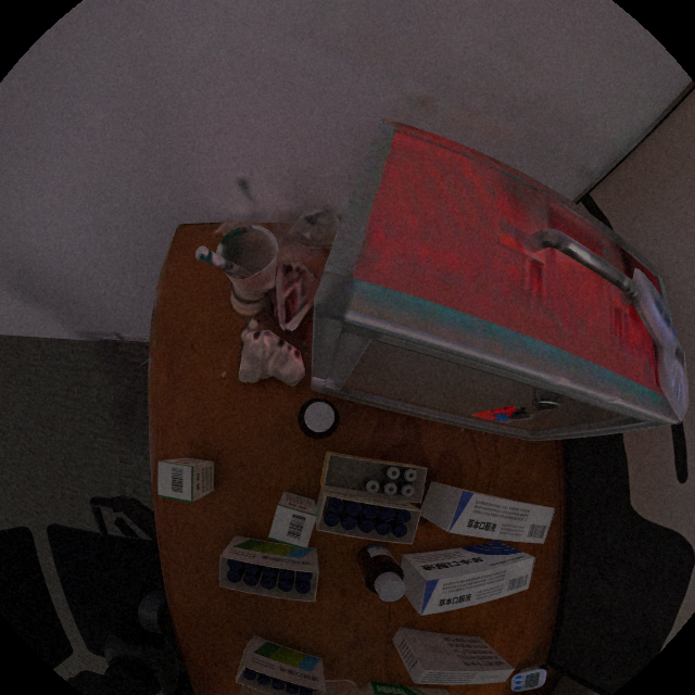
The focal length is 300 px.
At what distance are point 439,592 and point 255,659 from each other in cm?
23.6

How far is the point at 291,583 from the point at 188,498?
5.41 inches

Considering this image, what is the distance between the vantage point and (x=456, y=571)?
252 millimetres

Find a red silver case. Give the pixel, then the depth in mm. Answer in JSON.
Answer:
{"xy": [437, 325], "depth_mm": 133}

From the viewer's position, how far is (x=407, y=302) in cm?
13.4

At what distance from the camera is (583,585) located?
264 mm

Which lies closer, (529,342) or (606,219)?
(529,342)

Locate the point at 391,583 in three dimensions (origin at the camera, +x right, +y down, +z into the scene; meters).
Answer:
(0.042, 0.226, 0.224)

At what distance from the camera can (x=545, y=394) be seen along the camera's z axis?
0.17m

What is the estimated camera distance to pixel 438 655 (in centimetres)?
21.8

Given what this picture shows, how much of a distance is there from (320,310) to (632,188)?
1.414 ft

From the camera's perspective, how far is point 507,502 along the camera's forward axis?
0.27 meters

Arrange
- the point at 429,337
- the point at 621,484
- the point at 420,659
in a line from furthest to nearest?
the point at 621,484 > the point at 420,659 > the point at 429,337

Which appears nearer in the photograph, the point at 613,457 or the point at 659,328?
the point at 659,328

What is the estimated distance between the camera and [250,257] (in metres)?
0.38

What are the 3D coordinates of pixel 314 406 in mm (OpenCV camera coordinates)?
(-30, 54, 268)

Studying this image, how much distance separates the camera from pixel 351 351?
0.19m

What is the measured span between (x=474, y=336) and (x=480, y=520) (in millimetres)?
243

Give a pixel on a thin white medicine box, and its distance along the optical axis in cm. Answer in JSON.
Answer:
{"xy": [442, 658], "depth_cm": 21.1}
